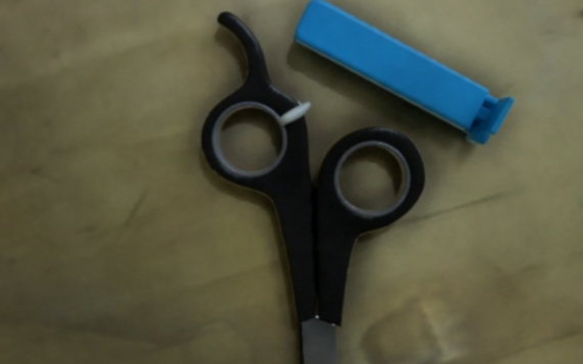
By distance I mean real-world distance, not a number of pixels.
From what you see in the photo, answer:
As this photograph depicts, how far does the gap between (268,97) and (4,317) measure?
10.2cm

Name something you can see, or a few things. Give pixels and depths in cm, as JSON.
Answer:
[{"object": "black scissors", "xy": [331, 249], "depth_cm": 15.2}, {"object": "small blue bag clip", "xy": [392, 71], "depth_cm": 14.5}]

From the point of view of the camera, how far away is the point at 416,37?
154 mm

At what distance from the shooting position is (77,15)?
0.512ft

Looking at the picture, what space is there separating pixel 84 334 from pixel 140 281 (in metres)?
0.024

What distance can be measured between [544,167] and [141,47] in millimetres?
119

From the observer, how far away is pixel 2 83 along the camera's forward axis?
0.158 m

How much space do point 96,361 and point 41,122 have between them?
0.071 m

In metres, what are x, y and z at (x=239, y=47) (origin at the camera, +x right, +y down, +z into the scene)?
(-0.015, -0.037, 0.156)

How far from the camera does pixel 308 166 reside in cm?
15.1

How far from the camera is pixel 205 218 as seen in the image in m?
0.160

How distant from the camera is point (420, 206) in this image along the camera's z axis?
0.519 feet

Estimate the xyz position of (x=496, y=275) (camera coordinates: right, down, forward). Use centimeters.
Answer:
(6.0, 2.7, 15.9)

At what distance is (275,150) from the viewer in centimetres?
15.8

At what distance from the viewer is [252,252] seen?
0.160 meters
